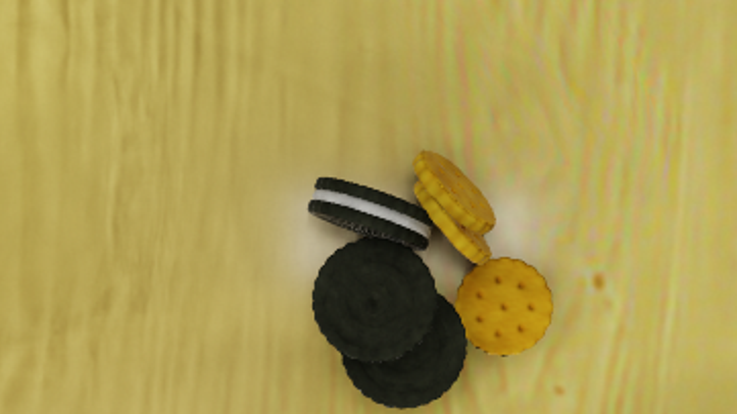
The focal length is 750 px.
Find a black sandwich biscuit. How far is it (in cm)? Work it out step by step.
Position in the image: (354, 306)
Opposite edges: (374, 236), (374, 362)
Size in pixels = 362 - 236 = 126 px
True size ≈ 4.0 cm
Depth = focal length · true size / size in pixels = 750 · 4.0 / 126 = 23.8 cm
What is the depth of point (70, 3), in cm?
25.2
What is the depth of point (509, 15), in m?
0.265
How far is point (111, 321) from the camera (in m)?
0.253
